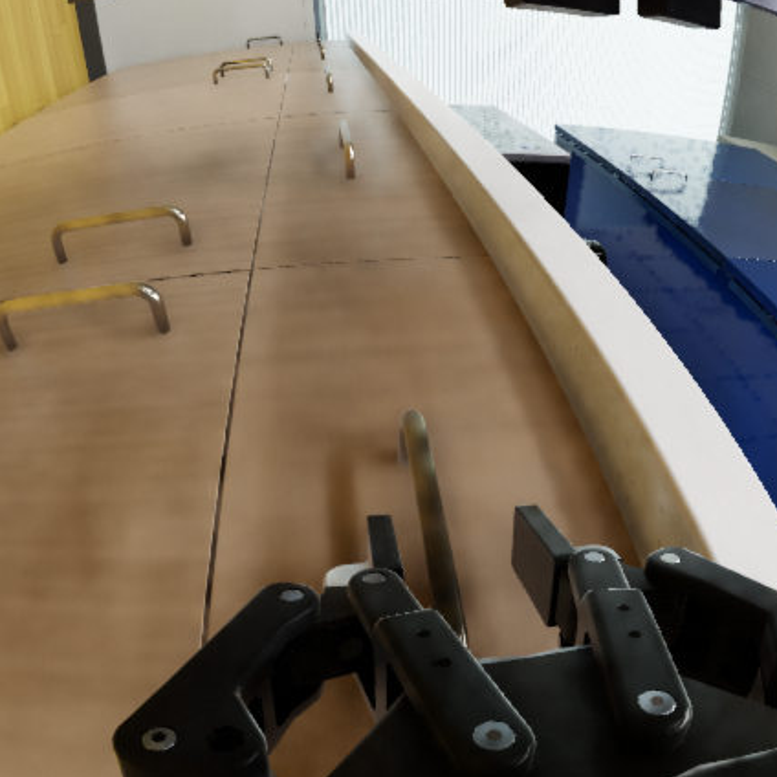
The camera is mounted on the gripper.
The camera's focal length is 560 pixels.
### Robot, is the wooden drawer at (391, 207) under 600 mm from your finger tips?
Yes.

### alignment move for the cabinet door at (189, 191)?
Left 169 mm, then up 170 mm.

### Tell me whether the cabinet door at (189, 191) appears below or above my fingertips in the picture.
Above.

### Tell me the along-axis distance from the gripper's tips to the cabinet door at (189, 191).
344 mm.

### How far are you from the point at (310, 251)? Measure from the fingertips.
247 mm.

